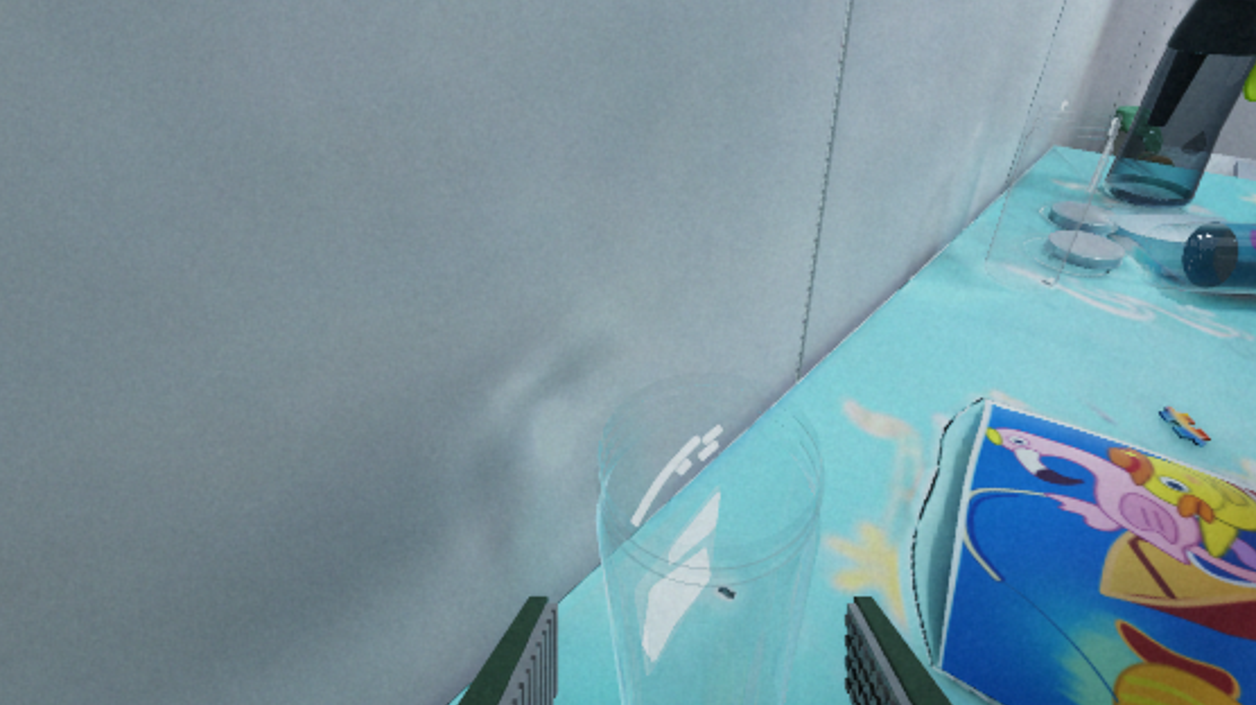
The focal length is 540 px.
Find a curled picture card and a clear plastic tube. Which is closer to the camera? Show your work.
Curled picture card: at (1132, 547), depth ≈ 19.7 cm
Clear plastic tube: at (676, 563), depth ≈ 9.1 cm
Compare the depths: 9.1 < 19.7
Answer: clear plastic tube
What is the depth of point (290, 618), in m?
0.12
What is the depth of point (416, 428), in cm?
13.1
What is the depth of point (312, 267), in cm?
10.1
